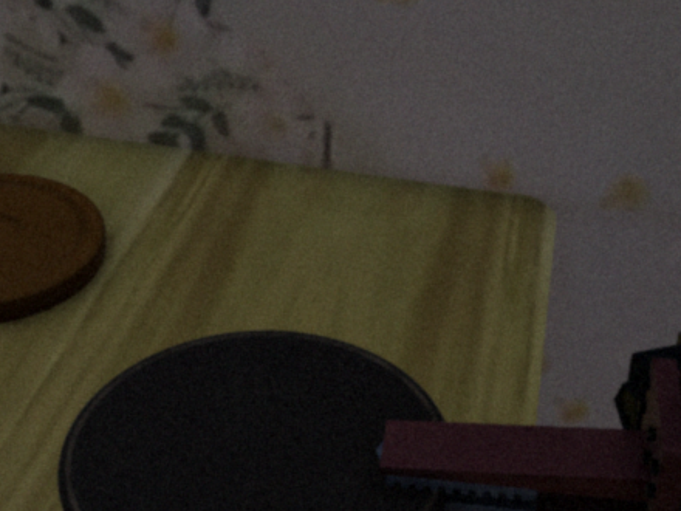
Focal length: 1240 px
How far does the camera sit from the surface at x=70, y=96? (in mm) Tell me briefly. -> Around 660 millimeters.
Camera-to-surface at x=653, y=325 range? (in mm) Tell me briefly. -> 680 millimeters.
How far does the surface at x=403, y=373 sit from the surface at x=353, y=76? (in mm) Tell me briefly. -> ~281 millimeters
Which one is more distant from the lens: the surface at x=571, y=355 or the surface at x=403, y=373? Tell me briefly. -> It's the surface at x=571, y=355.
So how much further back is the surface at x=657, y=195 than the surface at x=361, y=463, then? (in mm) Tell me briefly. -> Depth difference is 289 millimeters.
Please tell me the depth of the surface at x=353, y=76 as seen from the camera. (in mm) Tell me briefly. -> Estimated at 627 millimeters.
